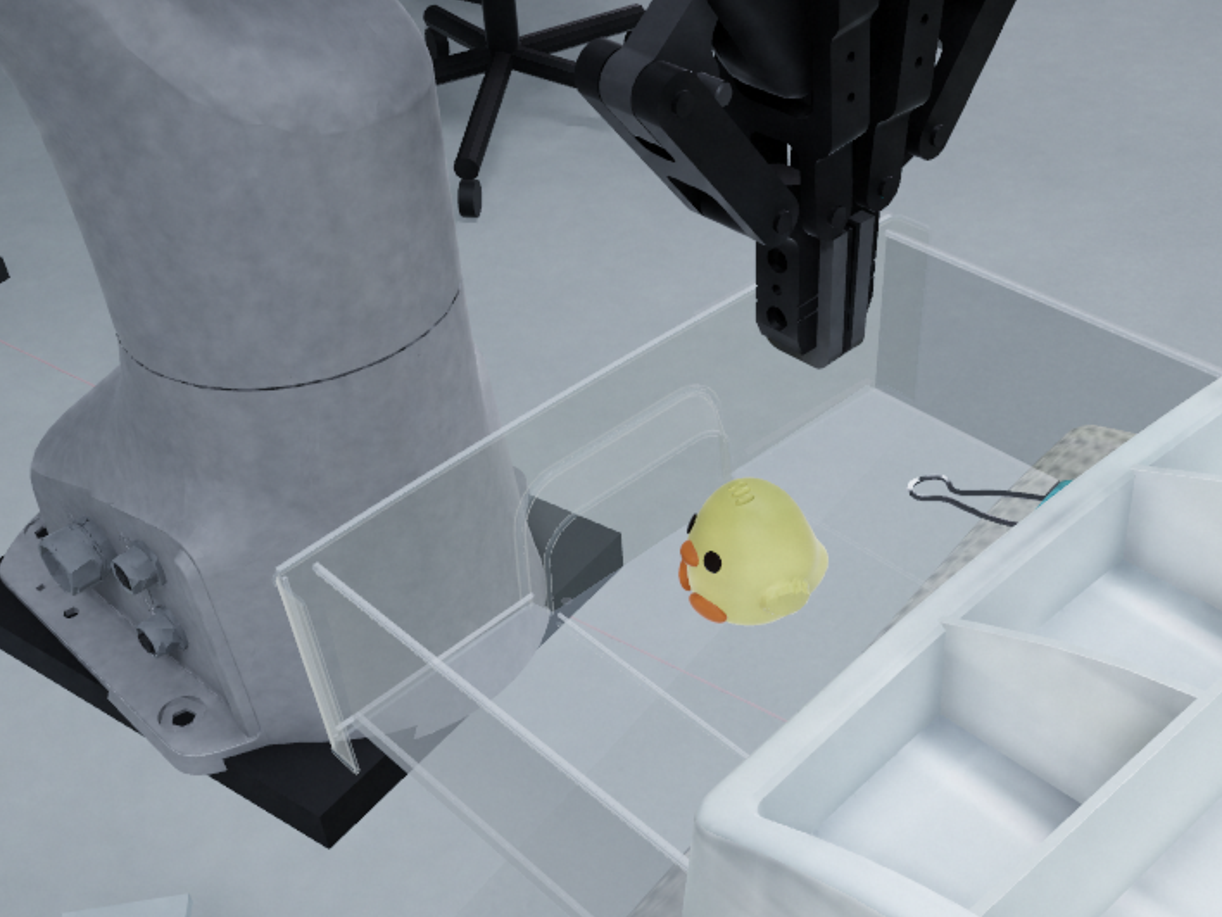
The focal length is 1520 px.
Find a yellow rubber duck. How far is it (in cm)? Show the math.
Pixel: (779, 570)
Edges: (696, 611), (799, 508)
Span in the image = √((799 - 696)² + (611 - 508)²) = 146 px
Real span ≈ 3.6 cm
Depth = focal length · real span / span in the image = 1520 · 3.6 / 146 = 37.5 cm
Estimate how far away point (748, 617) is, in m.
0.379
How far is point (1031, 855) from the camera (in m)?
0.209
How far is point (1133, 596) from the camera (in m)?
0.297
